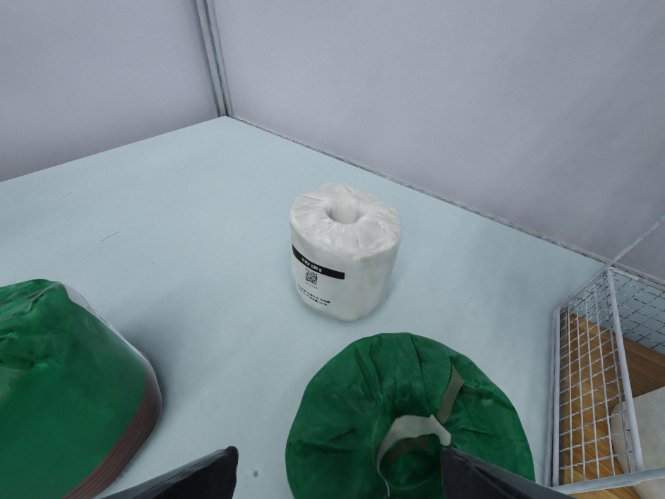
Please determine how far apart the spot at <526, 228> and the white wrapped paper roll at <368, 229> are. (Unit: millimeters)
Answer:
Roughly 383 millimeters.
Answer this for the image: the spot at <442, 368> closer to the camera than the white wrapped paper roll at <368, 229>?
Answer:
Yep.
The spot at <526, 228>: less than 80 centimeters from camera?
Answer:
Yep.
